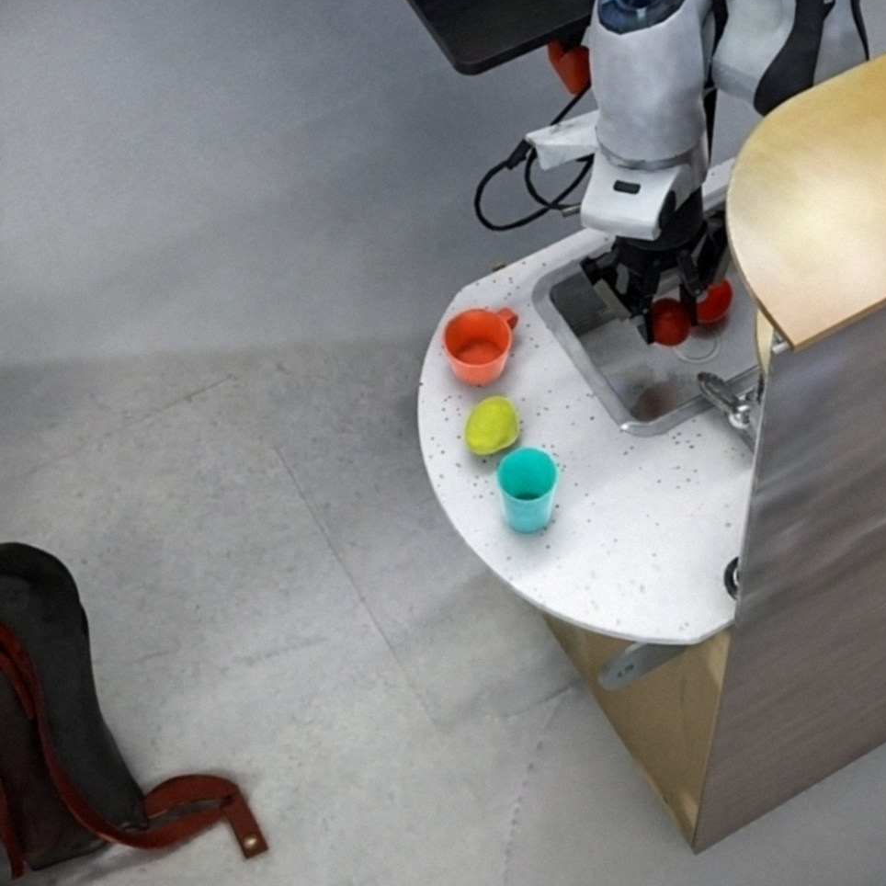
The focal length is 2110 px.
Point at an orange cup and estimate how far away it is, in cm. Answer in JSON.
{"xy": [472, 358], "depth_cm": 180.6}
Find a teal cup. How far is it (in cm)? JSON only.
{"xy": [536, 488], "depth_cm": 172.8}
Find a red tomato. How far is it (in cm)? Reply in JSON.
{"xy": [672, 332], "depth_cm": 180.1}
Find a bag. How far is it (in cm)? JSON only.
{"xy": [42, 763], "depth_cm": 203.7}
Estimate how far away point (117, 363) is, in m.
2.460
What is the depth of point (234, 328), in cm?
249.0
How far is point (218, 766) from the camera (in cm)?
219.5
